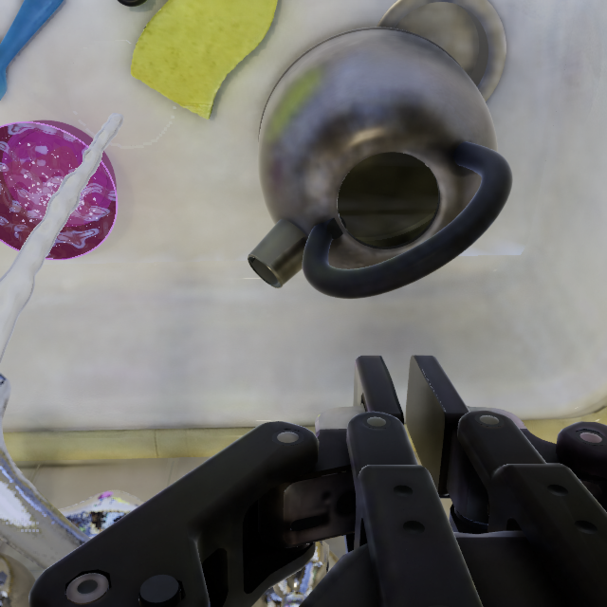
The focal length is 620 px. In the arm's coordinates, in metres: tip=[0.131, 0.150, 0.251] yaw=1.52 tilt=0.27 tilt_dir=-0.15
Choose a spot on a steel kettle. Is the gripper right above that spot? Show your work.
Steel kettle: at (357, 100)
Spot straight below the gripper: (339, 109)
Gap right in the picture ~ 0.012 m
Gap up in the picture ~ 0.007 m
Picture right, in the arm's axes = (cos(yaw), sin(yaw)) = (cos(1.52), sin(1.52)) = (0.051, 0.999)
Picture up, in the arm's axes = (-sin(yaw), cos(yaw)) = (-0.999, 0.051)
Move = gap right * picture right + gap up * picture up = 0.012 * (0.051, 0.999) + 0.007 * (-0.999, 0.051) = (-0.006, 0.012) m
Goal = tip + move = (0.131, 0.150) + (-0.006, 0.012) = (0.125, 0.162) m
Distance to move = sqrt((-0.006)**2 + 0.012**2) = 0.013 m
Lined up (within 0.02 m)? 0.013 < 0.02, so yes
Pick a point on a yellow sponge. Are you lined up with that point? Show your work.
Yellow sponge: at (193, 60)
Spot straight below the gripper: (339, 109)
Gap right in the picture ~ -0.109 m
Gap up in the picture ~ 0.009 m
Picture right, in the arm's axes = (cos(yaw), sin(yaw)) = (cos(1.52), sin(1.52)) = (0.051, 0.999)
Picture up, in the arm's axes = (-sin(yaw), cos(yaw)) = (-0.999, 0.051)
Move = gap right * picture right + gap up * picture up = -0.109 * (0.051, 0.999) + 0.009 * (-0.999, 0.051) = (-0.015, -0.108) m
Goal = tip + move = (0.131, 0.150) + (-0.015, -0.108) = (0.116, 0.042) m
Distance to move = sqrt((-0.015)**2 + (-0.108)**2) = 0.109 m
Lined up (within 0.02 m)? 0.109 >= 0.02, so no
